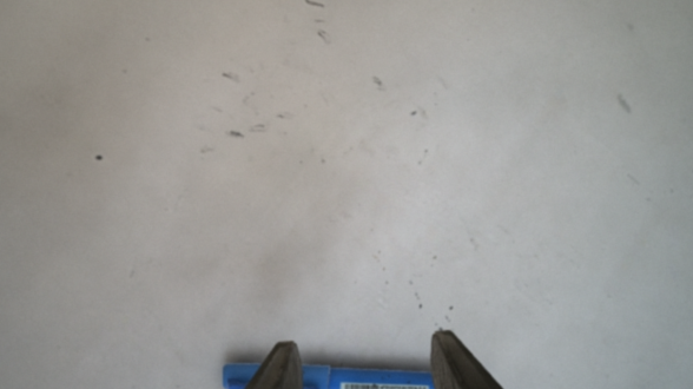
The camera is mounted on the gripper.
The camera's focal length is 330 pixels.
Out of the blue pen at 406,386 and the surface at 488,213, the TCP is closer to the blue pen at 406,386.
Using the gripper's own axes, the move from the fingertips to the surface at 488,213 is 7.6 centimeters to the right, 1.3 centimeters down and 9.5 centimeters forward.
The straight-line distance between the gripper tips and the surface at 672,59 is 25.3 centimeters.
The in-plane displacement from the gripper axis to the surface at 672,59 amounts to 19.5 centimeters to the right and 6.2 centimeters up.
